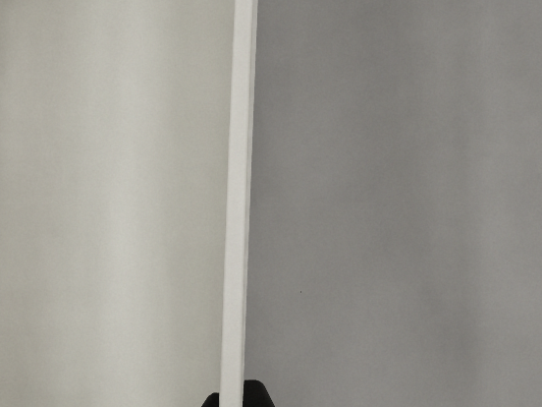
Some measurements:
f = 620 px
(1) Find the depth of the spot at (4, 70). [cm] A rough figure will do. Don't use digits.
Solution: Nineteen centimetres.
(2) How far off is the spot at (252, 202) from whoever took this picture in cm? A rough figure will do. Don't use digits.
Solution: Twenty-one centimetres.
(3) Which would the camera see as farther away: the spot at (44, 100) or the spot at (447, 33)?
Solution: The spot at (447, 33).
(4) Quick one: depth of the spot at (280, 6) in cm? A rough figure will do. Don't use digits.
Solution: Twenty-two centimetres.
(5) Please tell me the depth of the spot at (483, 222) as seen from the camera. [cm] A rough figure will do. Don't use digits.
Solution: Twenty-one centimetres.
